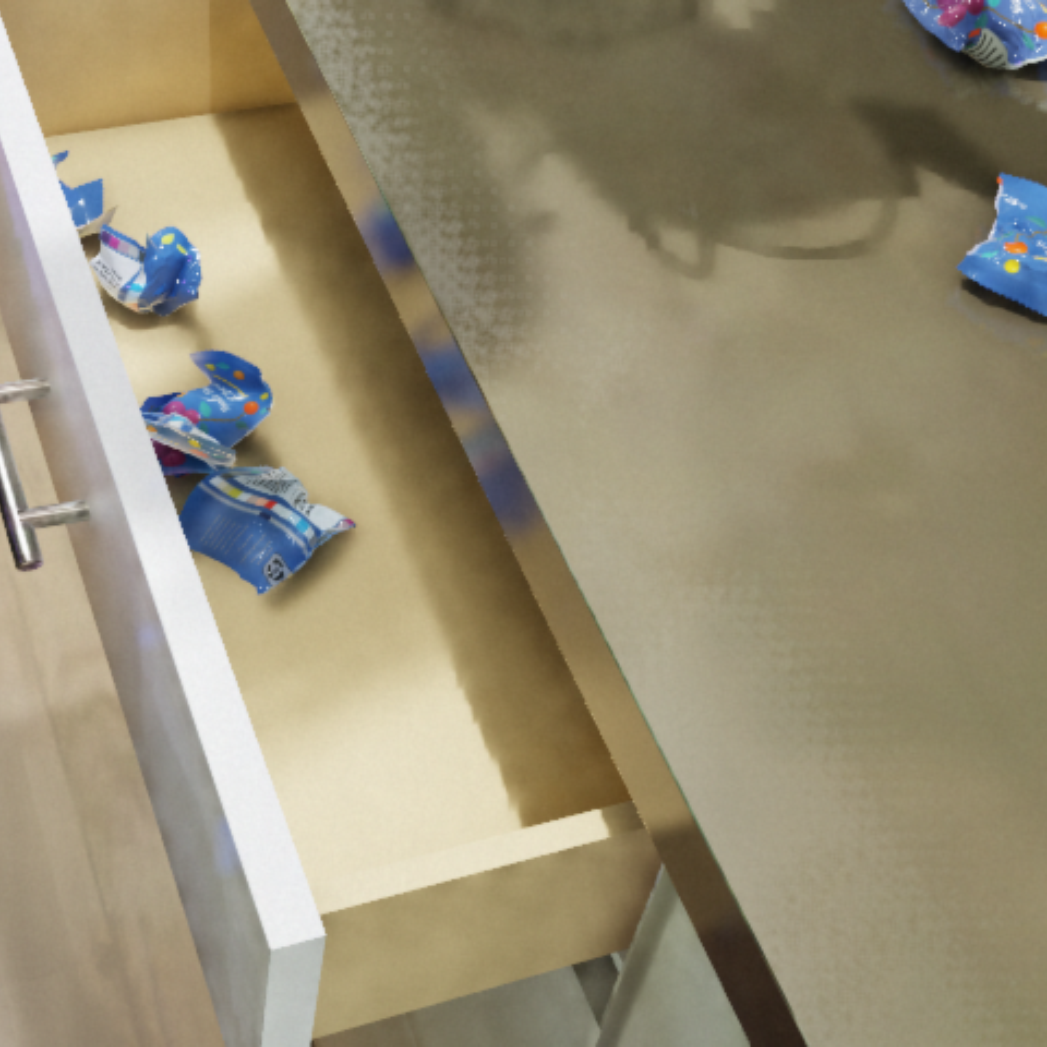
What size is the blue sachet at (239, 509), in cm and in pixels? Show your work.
True size ≈ 6.0 cm
Edges: (202, 480), (305, 562)
Size in pixels = √((305 − 202)² + (562 − 480)²) = 132 px
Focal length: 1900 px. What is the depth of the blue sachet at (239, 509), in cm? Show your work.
Distance = focal length × true size / size in pixels = 1900 × 6.0 / 132 = 86.4 cm
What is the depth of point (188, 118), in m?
1.07
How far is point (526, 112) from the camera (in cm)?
83.2
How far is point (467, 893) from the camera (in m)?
0.68
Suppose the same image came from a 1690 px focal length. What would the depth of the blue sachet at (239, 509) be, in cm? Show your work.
Distance = focal length × true size / size in pixels = 1690 × 6.0 / 132 = 76.8 cm
